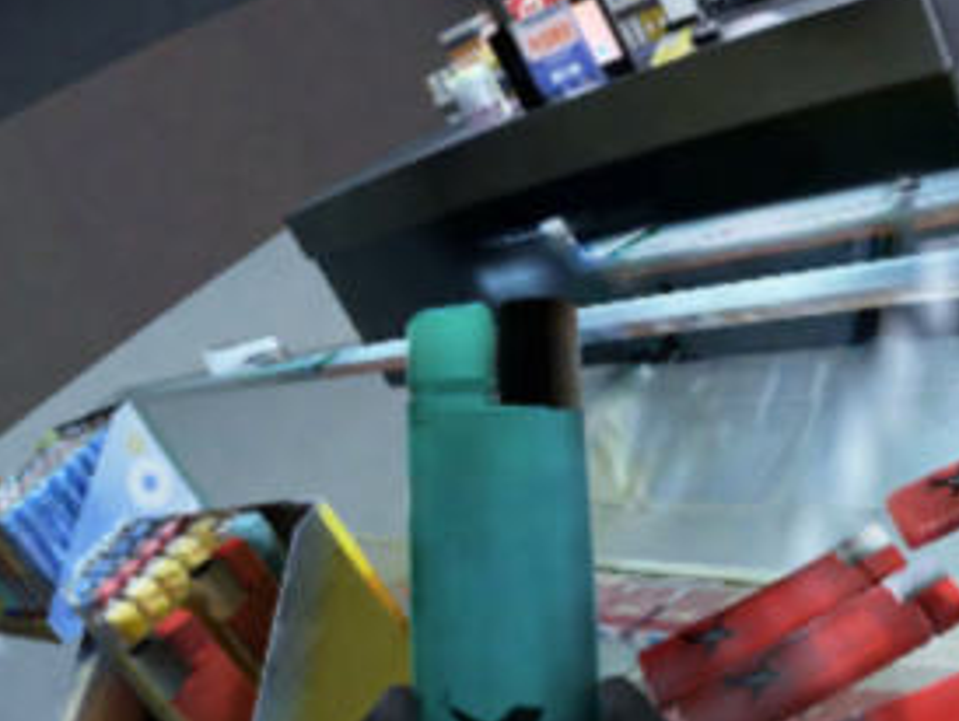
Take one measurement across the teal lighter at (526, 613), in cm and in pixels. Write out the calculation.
Physical span ≈ 2.3 cm
Edge pixels: (409, 618), (597, 610)
Apparent span = √((597 − 409)² + (618 − 610)²) = 188 px
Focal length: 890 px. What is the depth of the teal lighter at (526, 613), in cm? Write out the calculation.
Depth = focal length × physical span / apparent span = 890 × 2.3 / 188 = 10.9 cm
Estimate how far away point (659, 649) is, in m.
0.242
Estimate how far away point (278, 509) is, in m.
0.276
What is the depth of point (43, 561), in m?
0.483
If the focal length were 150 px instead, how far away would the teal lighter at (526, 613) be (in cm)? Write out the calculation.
Depth = focal length × physical span / apparent span = 150 × 2.3 / 188 = 1.8 cm
